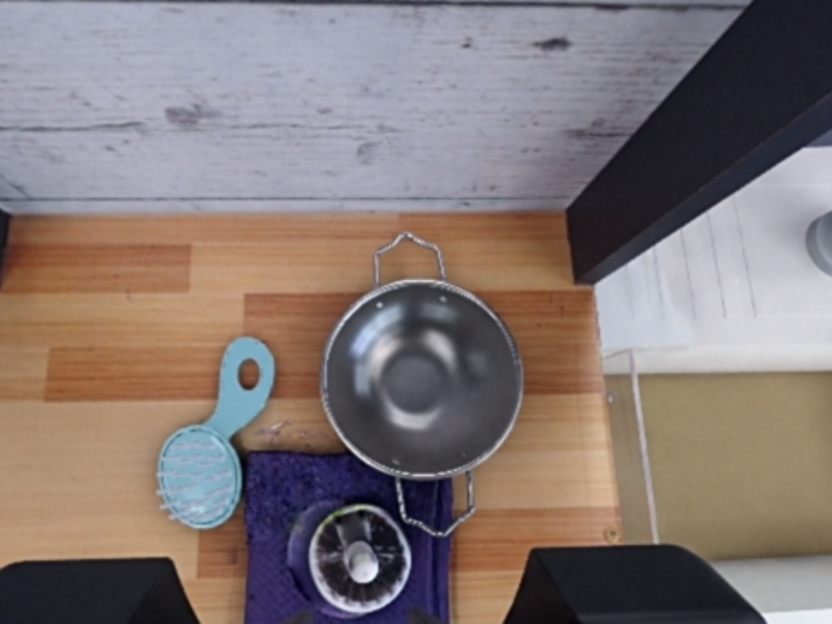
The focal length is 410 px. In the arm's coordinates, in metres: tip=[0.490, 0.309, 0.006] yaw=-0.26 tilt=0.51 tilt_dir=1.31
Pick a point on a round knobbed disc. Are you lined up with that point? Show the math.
Round knobbed disc: at (367, 566)
Spot straight below the gripper: (360, 574)
Offset right in the picture: about 0.003 m
Offset up in the picture: about 0.009 m
Picture right, in the arm's axes = (cos(yaw), sin(yaw)) = (cos(-0.26), sin(-0.26)) = (0.966, -0.257)
Picture up, in the arm's axes = (-sin(yaw), cos(yaw)) = (0.257, 0.966)
Move = offset right * picture right + offset up * picture up = 0.003 * (0.966, -0.257) + 0.009 * (0.257, 0.966) = (0.005, 0.008) m
Goal = tip + move = (0.490, 0.309) + (0.005, 0.008) = (0.495, 0.317) m
Length of the move = sqrt(0.005^2 + 0.008^2) = 0.009 m
Lined up (within 0.02 m)? 0.009 < 0.02, so yes
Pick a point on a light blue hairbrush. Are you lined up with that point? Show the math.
Light blue hairbrush: at (198, 454)
Spot straight below the gripper: (360, 574)
Offset right in the picture: about -0.082 m
Offset up in the picture: about 0.055 m
Picture right, in the arm's axes = (cos(yaw), sin(yaw)) = (cos(-0.26), sin(-0.26)) = (0.966, -0.257)
Picture up, in the arm's axes = (-sin(yaw), cos(yaw)) = (0.257, 0.966)
Move = offset right * picture right + offset up * picture up = -0.082 * (0.966, -0.257) + 0.055 * (0.257, 0.966) = (-0.065, 0.074) m
Goal = tip + move = (0.490, 0.309) + (-0.065, 0.074) = (0.425, 0.383) m
Length of the move = sqrt((-0.065)^2 + 0.074^2) = 0.098 m
Lined up (within 0.02 m)? 0.098 >= 0.02, so no
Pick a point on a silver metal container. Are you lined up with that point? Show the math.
Silver metal container: at (442, 346)
Spot straight below the gripper: (360, 574)
Offset right in the picture: about 0.047 m
Offset up in the picture: about 0.112 m
Picture right, in the arm's axes = (cos(yaw), sin(yaw)) = (cos(-0.26), sin(-0.26)) = (0.966, -0.257)
Picture up, in the arm's axes = (-sin(yaw), cos(yaw)) = (0.257, 0.966)
Move = offset right * picture right + offset up * picture up = 0.047 * (0.966, -0.257) + 0.112 * (0.257, 0.966) = (0.074, 0.096) m
Goal = tip + move = (0.490, 0.309) + (0.074, 0.096) = (0.564, 0.405) m
Length of the move = sqrt(0.074^2 + 0.096^2) = 0.121 m
Lined up (within 0.02 m)? 0.121 >= 0.02, so no
